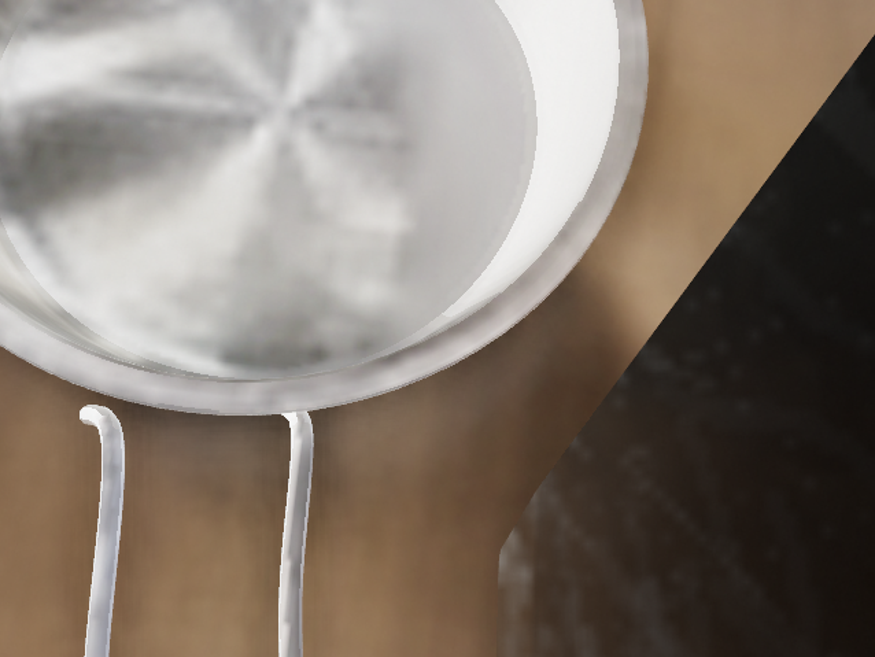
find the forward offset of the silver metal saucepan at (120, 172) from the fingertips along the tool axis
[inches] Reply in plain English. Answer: The remaining forward travel before the fingers are even with the silver metal saucepan at (120, 172) is 2.0 in.
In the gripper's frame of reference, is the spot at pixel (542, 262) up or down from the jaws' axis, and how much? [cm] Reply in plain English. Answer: In the gripper's own frame, the vertical correction needed to align with the spot at pixel (542, 262) is 2.9 cm up.
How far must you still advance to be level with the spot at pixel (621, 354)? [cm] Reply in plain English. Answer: Looking down the gripper's axis, the fingertips are behind the spot at pixel (621, 354) by 3.9 cm.
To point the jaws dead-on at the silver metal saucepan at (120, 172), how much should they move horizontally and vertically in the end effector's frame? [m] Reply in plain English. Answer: In the gripper's frame, pointing the fingers straight at the silver metal saucepan at (120, 172) calls for a shift of 0.020 m left and 0.037 m up.
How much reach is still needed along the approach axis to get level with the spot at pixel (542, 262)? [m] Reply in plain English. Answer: The forward offset of the spot at pixel (542, 262) from the gripper's fingertips along the tool axis is 0.018 m.
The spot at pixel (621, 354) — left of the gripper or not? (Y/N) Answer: N
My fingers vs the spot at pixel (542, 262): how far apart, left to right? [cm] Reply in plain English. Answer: The arm's lateral step to align the jaws with the spot at pixel (542, 262) is 3.3 cm right.
